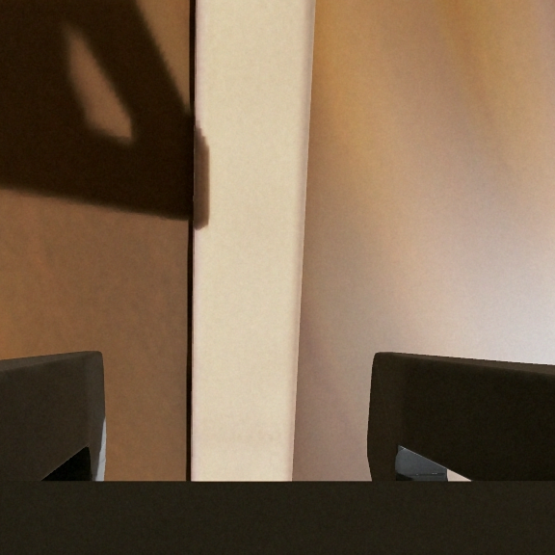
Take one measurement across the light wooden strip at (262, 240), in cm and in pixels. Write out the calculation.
Physical size ≈ 1.8 cm
Endpoints: (192, 239), (303, 241)
Size in pixels = √((303 − 192)² + (241 − 239)²) = 111 px
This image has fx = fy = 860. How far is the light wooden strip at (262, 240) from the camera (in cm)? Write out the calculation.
Depth = focal length × physical size ÷ size in pixels = 860 × 1.8 ÷ 111 = 13.9 cm
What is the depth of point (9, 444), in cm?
6.1
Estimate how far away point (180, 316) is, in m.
0.149
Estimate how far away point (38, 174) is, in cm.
14.2
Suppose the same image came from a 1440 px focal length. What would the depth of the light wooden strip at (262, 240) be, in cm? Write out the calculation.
Depth = focal length × physical size ÷ size in pixels = 1440 × 1.8 ÷ 111 = 23.4 cm
